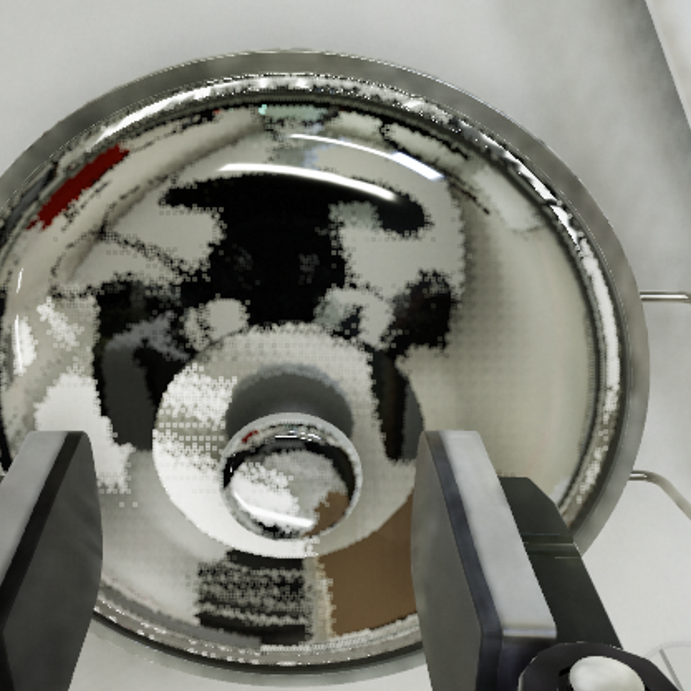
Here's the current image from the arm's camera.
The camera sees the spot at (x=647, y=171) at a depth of 15.2 centimeters.
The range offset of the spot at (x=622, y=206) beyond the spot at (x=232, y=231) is 4.5 centimeters.
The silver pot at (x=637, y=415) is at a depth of 12.8 centimeters.
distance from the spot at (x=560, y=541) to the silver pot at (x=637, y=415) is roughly 4.2 centimeters
